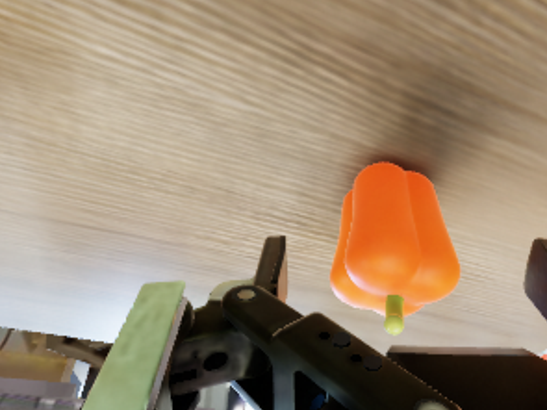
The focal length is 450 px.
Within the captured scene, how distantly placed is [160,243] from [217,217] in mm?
42

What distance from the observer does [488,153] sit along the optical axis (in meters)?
0.18

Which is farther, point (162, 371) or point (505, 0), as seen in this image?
point (505, 0)

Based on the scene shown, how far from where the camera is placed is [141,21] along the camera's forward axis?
5.94 inches

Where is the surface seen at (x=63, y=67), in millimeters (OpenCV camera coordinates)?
(-71, -47, 168)

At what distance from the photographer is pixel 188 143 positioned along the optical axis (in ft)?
0.63

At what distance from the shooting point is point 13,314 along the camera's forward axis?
0.33 metres

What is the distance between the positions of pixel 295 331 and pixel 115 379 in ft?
0.11

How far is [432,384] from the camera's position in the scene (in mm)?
84

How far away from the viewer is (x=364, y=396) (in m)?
0.07

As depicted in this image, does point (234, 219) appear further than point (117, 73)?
Yes

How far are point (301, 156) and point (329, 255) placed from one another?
0.256 ft

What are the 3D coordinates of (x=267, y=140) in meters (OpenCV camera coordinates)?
(-0.001, -0.026, 0.185)

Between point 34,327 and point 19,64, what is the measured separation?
0.24m

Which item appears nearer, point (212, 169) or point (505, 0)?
point (505, 0)

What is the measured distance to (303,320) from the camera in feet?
0.31

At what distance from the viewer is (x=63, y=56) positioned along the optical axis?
164 millimetres

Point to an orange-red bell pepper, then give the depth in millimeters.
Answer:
(394, 240), 152 millimeters
